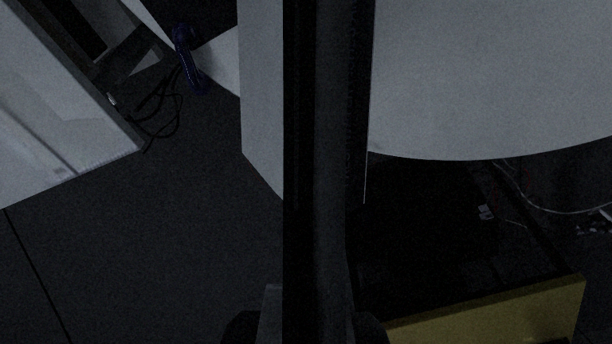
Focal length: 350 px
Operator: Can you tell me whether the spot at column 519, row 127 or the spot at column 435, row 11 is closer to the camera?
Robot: spot at column 435, row 11
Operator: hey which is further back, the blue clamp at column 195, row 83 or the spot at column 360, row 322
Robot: blue clamp at column 195, row 83
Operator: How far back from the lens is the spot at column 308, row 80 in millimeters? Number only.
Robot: 199
